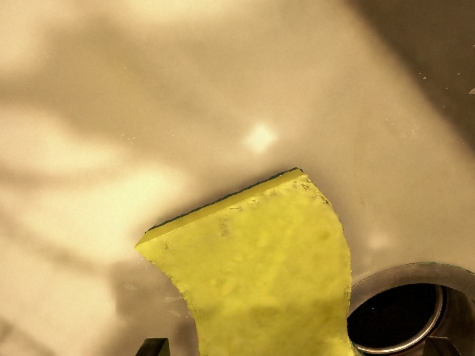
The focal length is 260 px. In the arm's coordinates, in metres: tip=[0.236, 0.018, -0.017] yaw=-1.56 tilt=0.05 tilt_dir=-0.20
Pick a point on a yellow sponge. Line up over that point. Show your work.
Yellow sponge: at (278, 242)
Going straight down, the gripper lands at: (291, 314)
Error right in the image ~ -0.005 m
Error up in the image ~ 0.033 m
Image right, in the arm's axes = (cos(yaw), sin(yaw)) = (cos(-1.56), sin(-1.56)) = (0.011, -1.000)
Image up, in the arm's axes = (-sin(yaw), cos(yaw)) = (1.000, 0.011)
Move = error right * image right + error up * image up = -0.005 * (0.011, -1.000) + 0.033 * (1.000, 0.011) = (0.033, 0.005) m
New position = tip + move = (0.236, 0.018) + (0.033, 0.005) = (0.269, 0.023) m
Length of the move = sqrt(0.033**2 + 0.005**2) = 0.033 m
Lined up before the move (within 0.02 m)? 0.033 >= 0.02, so no
